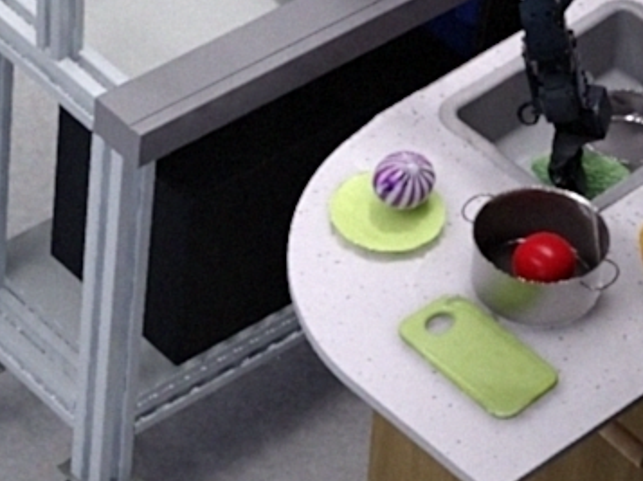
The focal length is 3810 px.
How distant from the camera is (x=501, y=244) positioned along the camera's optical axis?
3173 millimetres

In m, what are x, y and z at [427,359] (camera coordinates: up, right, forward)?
(-0.096, 0.086, 3.071)

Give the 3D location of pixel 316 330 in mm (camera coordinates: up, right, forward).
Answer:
(-73, -4, 3095)

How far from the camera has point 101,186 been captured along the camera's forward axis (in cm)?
328.1

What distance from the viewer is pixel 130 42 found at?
131.20 inches

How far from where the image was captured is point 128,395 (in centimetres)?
345.5

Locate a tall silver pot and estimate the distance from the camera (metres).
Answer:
(490,281), 3.092 metres

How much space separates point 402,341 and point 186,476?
2.096ft

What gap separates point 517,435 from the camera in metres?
3.024

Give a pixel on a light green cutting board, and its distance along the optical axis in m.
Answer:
[492, 357], 3.072 m

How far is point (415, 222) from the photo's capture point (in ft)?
10.454

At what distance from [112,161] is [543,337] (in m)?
0.412

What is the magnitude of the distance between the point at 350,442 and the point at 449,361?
67.0cm

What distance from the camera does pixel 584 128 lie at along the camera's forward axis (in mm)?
3218

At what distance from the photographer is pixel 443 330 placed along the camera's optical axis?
310.2cm
